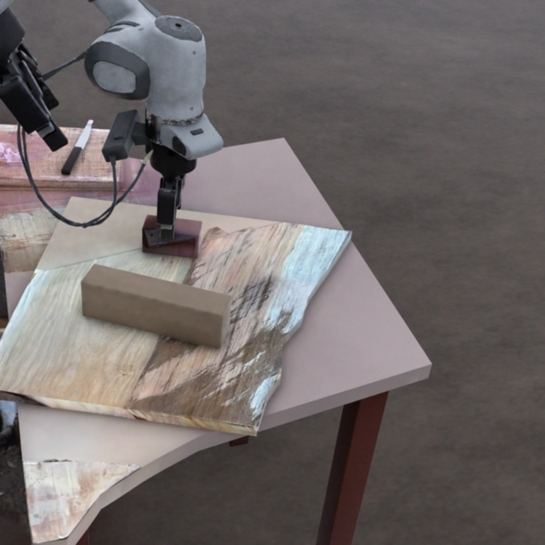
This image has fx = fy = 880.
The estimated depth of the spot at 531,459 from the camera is 2.33m.
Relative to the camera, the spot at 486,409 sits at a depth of 2.46m.
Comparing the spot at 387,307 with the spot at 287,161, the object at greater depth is the spot at 287,161.
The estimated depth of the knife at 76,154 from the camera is 1.69m.
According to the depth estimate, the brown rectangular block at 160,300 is 1.28m from the camera.
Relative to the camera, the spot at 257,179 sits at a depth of 1.74m.
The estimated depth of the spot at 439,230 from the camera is 3.17m.
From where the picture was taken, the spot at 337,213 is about 3.20m away.
